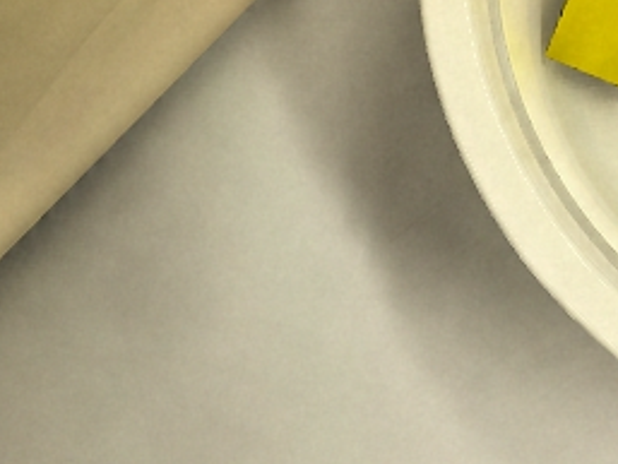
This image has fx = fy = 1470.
From the viewpoint of this photo, the spot at pixel (566, 198) is 0.217 meters away.
Between the spot at pixel (616, 344) and the spot at pixel (22, 455), the lens is nearest to the spot at pixel (616, 344).
The distance between the lens and the spot at pixel (354, 224) is 0.271 meters.
The scene depth at the spot at pixel (87, 140) is 0.260 meters.
Measured in 3D, the distance from the spot at pixel (87, 140) to the spot at pixel (479, 320) is 0.078 meters.
